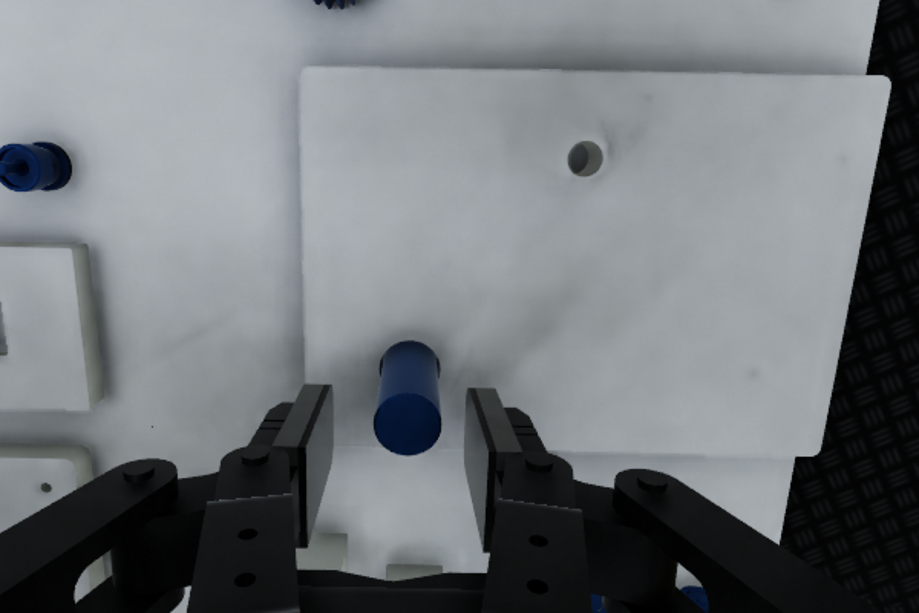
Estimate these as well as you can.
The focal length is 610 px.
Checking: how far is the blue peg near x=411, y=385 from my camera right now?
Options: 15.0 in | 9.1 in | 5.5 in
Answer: 5.5 in
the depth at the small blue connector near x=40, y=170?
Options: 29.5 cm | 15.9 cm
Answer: 15.9 cm
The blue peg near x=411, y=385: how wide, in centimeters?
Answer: 1.5 cm
